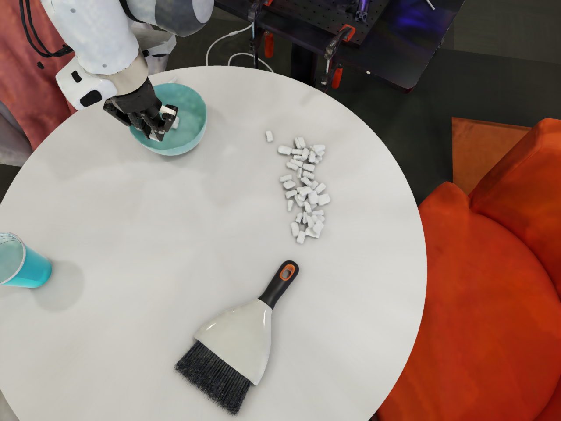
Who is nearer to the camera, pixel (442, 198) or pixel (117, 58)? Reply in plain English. I'd say pixel (117, 58).
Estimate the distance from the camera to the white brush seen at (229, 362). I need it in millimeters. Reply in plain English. I'd say 680 mm.
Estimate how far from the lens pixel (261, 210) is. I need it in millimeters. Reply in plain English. I'd say 817 mm.
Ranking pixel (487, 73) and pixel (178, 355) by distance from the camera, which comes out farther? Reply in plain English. Pixel (487, 73) is more distant.
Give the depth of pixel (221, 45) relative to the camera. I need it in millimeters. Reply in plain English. Somewhere near 1929 mm.
